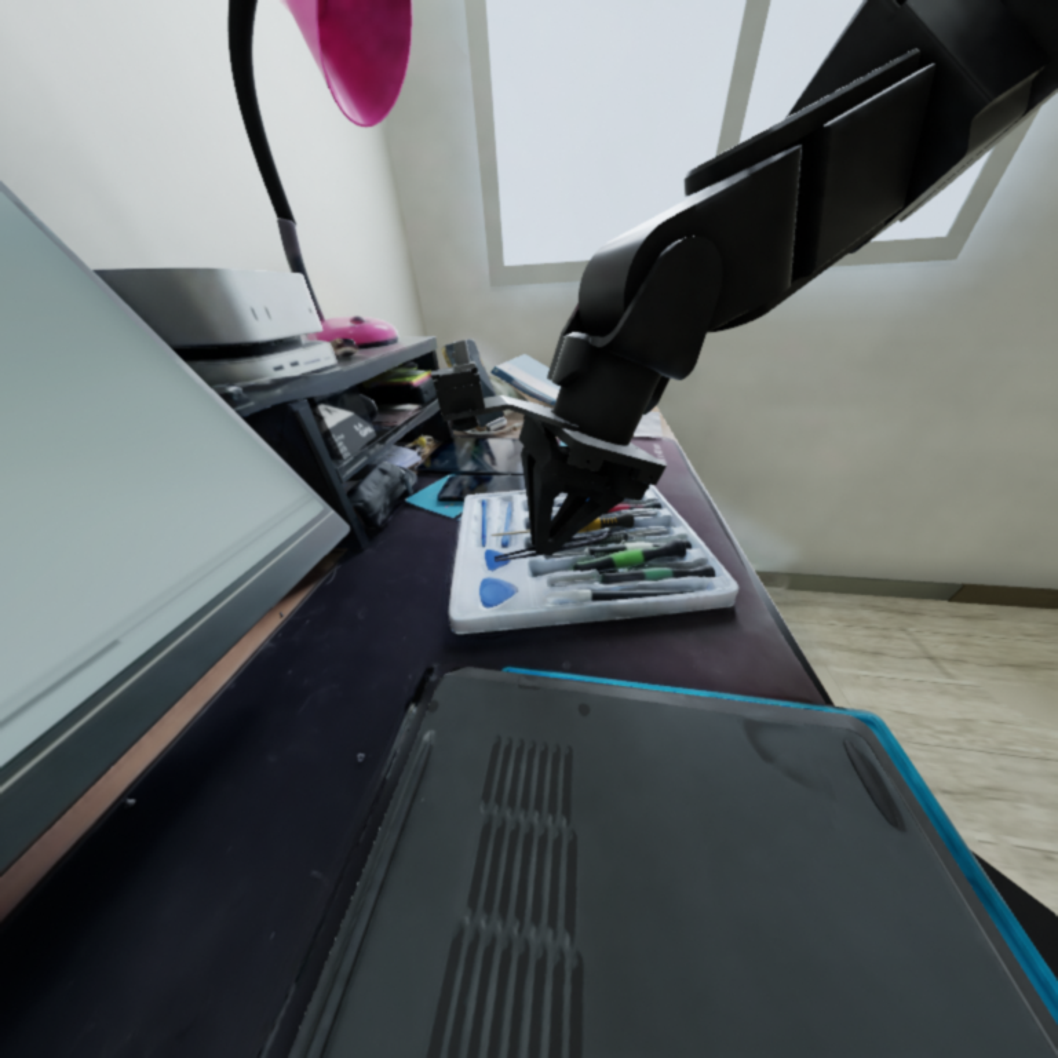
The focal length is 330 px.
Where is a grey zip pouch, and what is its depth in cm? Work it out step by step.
Location: (389, 484)
Edge pixels: (366, 476), (395, 511)
Apparent span = sqrt((395 - 366)**2 + (511 - 476)**2) = 45 px
Actual span ~ 5.5 cm
Distance from the camera = focal length * actual span / apparent span = 330 * 5.5 / 45 = 40.3 cm
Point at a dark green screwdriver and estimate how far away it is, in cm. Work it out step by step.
Location: (704, 572)
Edge pixels: (556, 585), (714, 569)
Apparent span = sqrt((714 - 556)**2 + (585 - 569)**2) = 159 px
Actual span ~ 13.8 cm
Distance from the camera = focal length * actual span / apparent span = 330 * 13.8 / 159 = 28.6 cm
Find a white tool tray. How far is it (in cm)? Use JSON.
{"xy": [471, 565], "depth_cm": 29.8}
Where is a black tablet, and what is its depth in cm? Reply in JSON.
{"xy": [495, 460], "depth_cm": 51.3}
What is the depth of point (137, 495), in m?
0.148
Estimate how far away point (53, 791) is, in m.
0.106
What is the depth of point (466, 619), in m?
0.250
